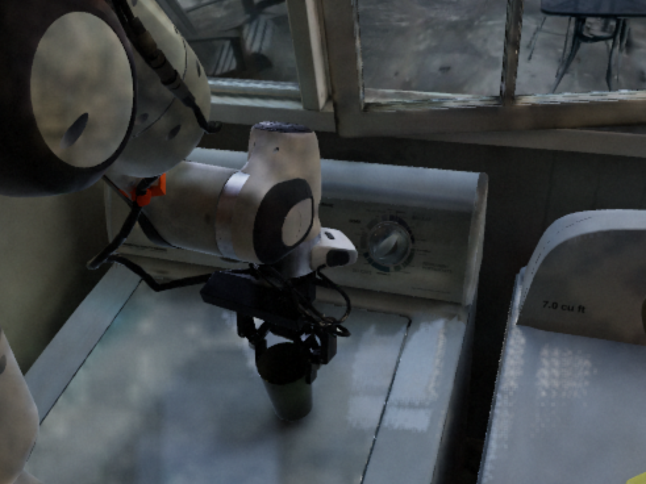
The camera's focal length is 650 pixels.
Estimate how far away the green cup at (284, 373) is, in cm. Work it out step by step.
Physical size ≈ 11.3 cm
Edge pixels: (273, 345), (303, 417)
Size in the image = √((303 − 273)² + (417 − 345)²) = 78 px
Distance = focal length × physical size / size in the image = 650 × 11.3 / 78 = 94.2 cm
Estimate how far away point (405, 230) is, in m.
1.039
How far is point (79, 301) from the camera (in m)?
1.283
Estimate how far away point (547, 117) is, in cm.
108.6
